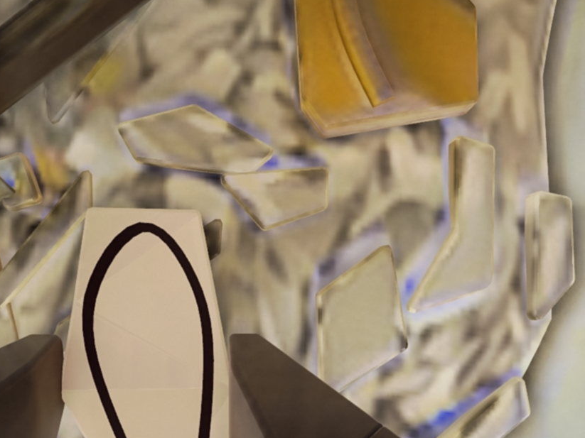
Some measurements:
Centering the tool tip on the yellow shard calls for a sideways translation of 31 mm to the right.
The forward distance from the fingertips along the gripper's pointing direction to the yellow shard is 18 mm.
